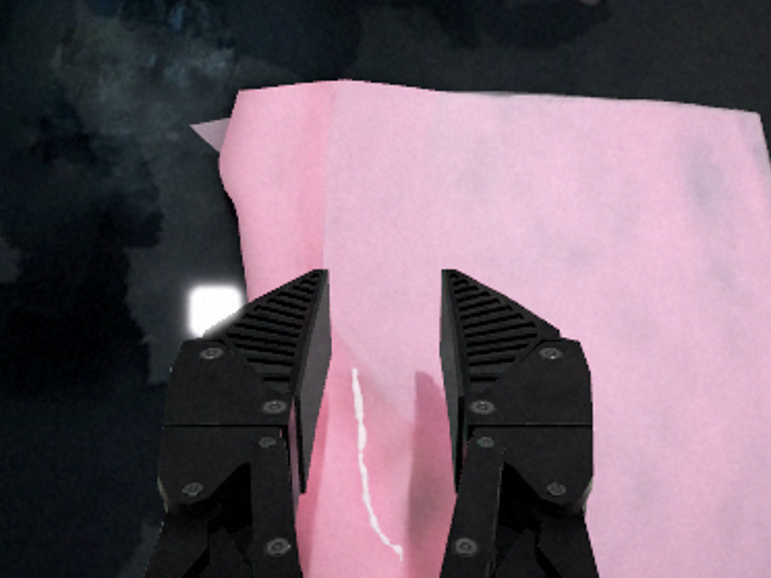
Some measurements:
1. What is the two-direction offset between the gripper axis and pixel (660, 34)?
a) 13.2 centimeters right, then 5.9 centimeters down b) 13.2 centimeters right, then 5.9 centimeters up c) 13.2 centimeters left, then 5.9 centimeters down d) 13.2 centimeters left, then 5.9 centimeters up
b) 13.2 centimeters right, then 5.9 centimeters up
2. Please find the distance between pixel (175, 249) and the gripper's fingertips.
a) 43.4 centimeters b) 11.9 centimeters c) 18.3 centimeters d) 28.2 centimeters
b) 11.9 centimeters
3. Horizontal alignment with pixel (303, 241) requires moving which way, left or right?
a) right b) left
b) left
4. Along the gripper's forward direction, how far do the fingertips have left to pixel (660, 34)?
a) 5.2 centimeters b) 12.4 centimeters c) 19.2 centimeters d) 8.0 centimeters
c) 19.2 centimeters
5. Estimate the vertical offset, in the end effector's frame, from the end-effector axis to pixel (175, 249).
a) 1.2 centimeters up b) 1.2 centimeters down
b) 1.2 centimeters down
